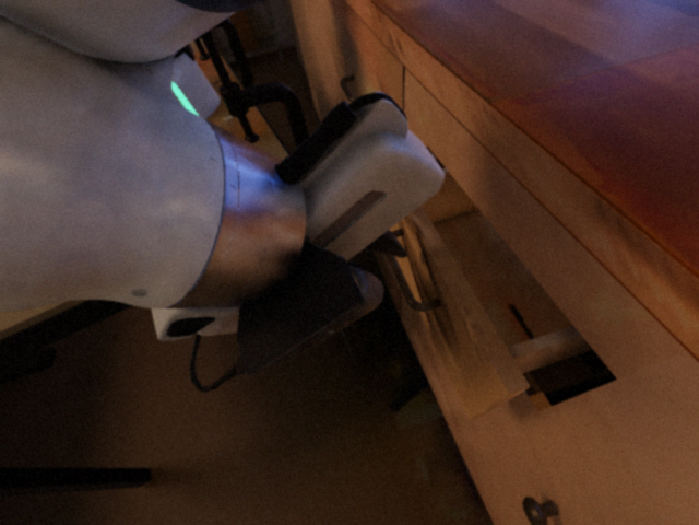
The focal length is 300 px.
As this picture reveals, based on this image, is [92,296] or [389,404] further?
[389,404]

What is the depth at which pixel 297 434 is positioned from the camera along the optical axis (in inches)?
35.63

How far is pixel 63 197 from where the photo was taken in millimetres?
77

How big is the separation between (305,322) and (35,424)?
4.777 feet

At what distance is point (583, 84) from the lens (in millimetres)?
230

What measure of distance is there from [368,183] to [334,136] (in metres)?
0.029

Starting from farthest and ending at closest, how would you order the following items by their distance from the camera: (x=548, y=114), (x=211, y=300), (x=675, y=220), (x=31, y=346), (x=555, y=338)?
(x=31, y=346)
(x=555, y=338)
(x=548, y=114)
(x=675, y=220)
(x=211, y=300)

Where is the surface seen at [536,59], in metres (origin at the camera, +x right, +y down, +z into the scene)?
(0.160, -0.173, 0.259)

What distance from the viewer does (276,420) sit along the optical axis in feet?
3.066

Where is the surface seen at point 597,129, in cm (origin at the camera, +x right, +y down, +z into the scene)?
(16.4, -8.8, 20.0)

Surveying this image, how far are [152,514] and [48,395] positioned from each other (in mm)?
621

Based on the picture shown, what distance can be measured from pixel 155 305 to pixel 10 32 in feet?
0.291

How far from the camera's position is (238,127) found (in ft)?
1.654

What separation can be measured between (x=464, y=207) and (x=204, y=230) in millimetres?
410

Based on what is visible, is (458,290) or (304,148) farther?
(458,290)

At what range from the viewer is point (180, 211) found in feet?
0.339

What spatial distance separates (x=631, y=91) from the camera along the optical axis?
21.8 centimetres

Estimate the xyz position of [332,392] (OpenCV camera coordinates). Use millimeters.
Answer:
(-54, 410, 959)

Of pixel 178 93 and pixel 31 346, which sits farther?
pixel 178 93

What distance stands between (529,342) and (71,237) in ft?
0.965

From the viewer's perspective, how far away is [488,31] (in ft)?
0.986

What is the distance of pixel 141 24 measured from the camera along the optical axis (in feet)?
0.281

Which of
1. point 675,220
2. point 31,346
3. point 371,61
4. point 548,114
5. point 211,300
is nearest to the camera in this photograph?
point 211,300
